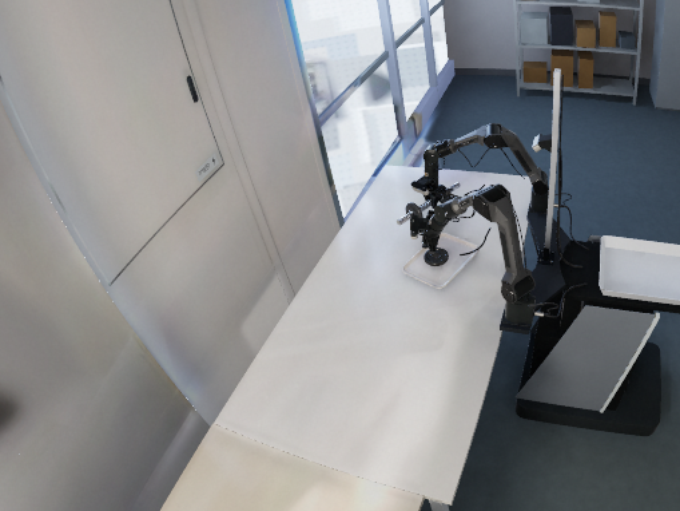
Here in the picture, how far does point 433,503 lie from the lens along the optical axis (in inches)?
49.23

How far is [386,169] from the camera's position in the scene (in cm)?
231.3

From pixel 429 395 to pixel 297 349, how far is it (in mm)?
478

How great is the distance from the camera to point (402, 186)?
216.5 centimetres

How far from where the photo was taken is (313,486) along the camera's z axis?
118.3 centimetres

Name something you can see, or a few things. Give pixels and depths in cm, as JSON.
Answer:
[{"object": "white tray", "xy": [448, 242], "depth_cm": 179.5}]

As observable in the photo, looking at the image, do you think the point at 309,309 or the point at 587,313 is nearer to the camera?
the point at 587,313

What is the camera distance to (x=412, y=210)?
1848 mm

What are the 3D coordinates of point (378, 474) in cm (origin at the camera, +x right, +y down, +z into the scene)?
(9.0, 58.0, 116.9)

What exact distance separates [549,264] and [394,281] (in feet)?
1.84

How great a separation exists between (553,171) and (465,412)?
2.539 ft

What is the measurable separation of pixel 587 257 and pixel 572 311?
0.677 feet

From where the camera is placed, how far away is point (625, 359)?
1.48 m

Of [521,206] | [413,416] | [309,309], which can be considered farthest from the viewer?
[521,206]

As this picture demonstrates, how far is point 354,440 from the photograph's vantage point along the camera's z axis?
1264 mm

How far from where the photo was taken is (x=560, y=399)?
1.78 metres

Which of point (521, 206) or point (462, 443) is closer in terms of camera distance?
point (462, 443)

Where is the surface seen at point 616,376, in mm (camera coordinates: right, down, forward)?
(1042, 475, 1556)
